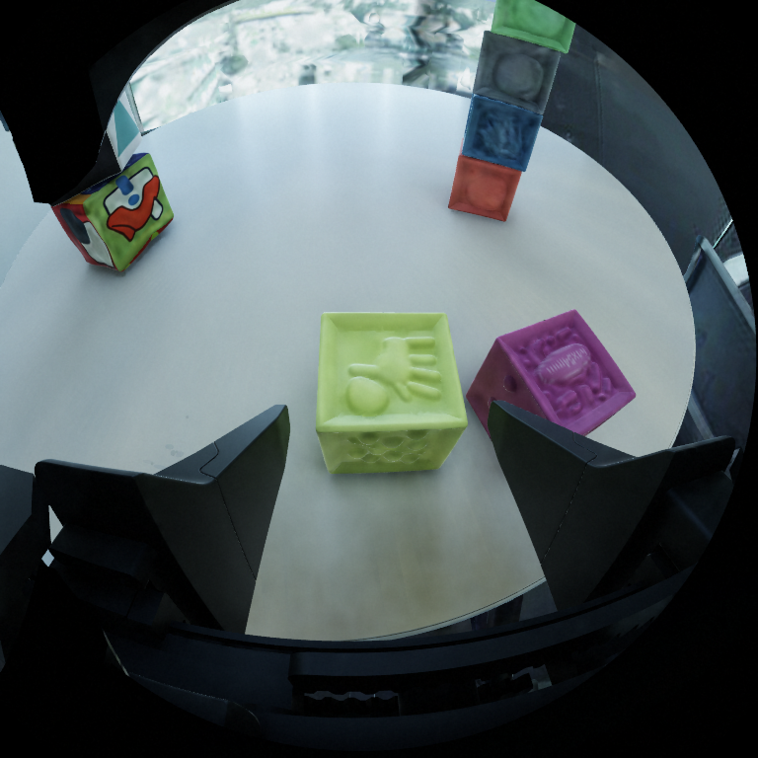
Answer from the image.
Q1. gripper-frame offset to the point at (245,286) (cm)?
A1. 9.0 cm left / 2.8 cm up / 13.2 cm forward

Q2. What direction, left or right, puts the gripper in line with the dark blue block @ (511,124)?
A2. Right

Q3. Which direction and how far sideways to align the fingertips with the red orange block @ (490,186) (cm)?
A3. 10.0 cm right

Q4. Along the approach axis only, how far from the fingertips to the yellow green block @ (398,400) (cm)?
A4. Approximately 1.1 cm

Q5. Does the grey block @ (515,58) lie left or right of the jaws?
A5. Right

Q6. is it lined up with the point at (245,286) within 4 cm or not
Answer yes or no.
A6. No

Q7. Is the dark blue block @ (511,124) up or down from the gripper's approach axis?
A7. Up

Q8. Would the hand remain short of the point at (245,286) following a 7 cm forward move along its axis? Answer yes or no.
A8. Yes

